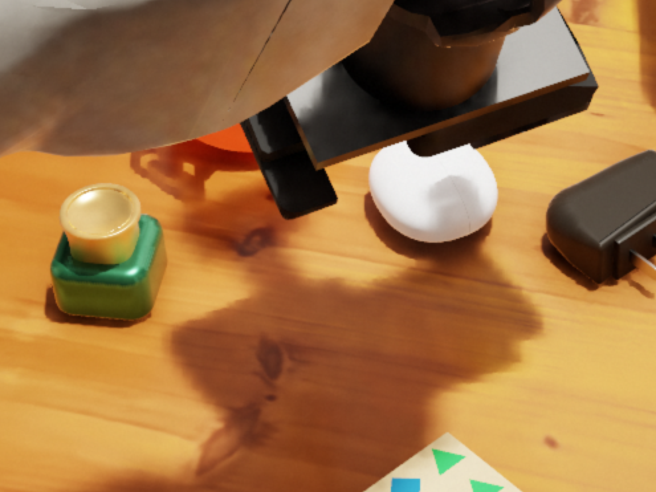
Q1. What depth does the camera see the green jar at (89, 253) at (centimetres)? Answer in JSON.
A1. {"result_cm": 87.7}

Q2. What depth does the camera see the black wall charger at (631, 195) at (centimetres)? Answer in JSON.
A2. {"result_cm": 89.4}

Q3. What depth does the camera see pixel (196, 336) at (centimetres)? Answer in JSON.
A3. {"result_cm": 88.4}

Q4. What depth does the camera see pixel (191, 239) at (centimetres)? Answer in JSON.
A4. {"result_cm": 92.3}

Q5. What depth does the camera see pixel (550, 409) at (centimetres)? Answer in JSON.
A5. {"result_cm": 84.7}

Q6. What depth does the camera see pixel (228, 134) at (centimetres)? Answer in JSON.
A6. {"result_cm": 93.9}

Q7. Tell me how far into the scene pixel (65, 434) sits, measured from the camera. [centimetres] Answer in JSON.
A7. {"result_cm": 85.2}

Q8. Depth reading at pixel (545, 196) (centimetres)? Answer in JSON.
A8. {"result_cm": 92.9}

